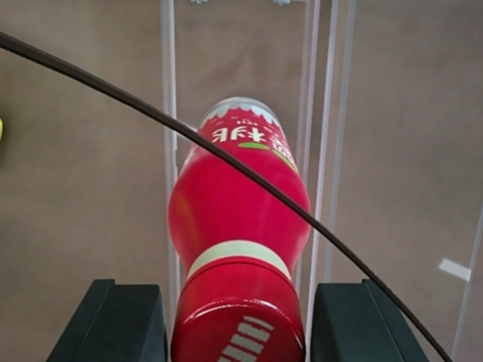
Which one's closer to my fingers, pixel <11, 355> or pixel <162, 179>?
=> pixel <162, 179>
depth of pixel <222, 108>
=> about 227 millimetres
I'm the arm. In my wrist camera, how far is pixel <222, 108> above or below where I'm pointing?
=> 22 millimetres up
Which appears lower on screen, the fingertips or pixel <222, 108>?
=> the fingertips
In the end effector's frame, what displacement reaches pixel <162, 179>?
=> 48 millimetres left, then 27 millimetres down, then 177 millimetres forward
